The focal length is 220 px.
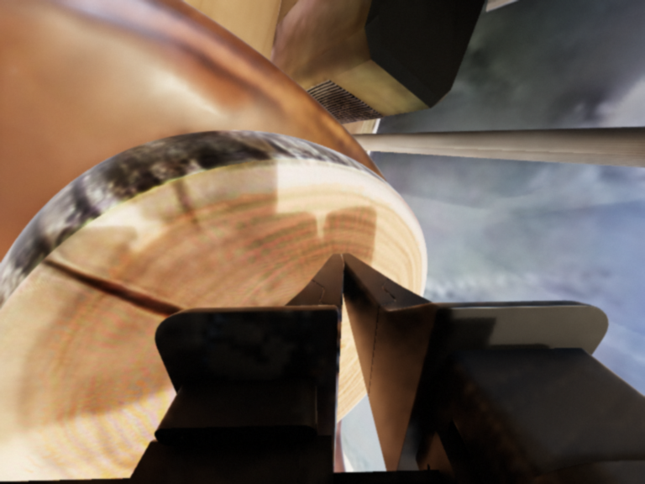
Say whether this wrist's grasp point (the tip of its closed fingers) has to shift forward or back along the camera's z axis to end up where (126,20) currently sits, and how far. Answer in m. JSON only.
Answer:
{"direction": "forward", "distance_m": 0.026}

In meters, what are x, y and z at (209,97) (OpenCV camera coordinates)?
(-0.085, -0.108, 0.165)

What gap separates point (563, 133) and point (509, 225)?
19.9 centimetres

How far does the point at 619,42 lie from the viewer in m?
0.338

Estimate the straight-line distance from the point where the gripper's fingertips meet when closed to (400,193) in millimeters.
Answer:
594

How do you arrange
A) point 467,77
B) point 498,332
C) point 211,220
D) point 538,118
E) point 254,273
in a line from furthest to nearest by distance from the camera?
point 467,77 → point 538,118 → point 254,273 → point 211,220 → point 498,332

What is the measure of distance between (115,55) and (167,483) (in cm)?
21.1

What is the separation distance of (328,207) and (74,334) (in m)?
0.145

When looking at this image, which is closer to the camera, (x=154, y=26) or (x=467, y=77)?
(x=154, y=26)

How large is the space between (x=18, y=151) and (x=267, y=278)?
163 millimetres

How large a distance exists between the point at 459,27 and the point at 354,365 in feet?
1.610

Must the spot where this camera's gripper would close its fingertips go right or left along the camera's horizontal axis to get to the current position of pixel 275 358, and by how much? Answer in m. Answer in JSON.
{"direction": "left", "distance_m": 0.016}

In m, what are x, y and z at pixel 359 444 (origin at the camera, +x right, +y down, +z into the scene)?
(0.116, 0.640, 0.698)

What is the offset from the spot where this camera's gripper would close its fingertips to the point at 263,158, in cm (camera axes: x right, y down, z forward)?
(-4.2, -5.7, 1.3)

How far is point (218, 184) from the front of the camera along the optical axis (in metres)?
0.112

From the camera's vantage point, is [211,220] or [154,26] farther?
[154,26]

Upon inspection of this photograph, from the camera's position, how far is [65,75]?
129mm

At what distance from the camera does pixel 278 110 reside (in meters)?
0.193

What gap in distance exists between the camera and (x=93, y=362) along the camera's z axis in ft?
0.370

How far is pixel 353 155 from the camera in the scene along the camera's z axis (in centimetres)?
25.4

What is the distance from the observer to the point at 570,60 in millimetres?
379

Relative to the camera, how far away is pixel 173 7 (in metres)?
0.144

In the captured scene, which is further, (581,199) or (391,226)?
(581,199)

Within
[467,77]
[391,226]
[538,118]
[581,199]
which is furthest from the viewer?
[467,77]

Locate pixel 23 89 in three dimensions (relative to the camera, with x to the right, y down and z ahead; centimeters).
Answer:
(-16.6, -8.5, 12.2)

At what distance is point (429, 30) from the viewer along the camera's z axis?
0.300 m

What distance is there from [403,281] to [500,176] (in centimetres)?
39.7
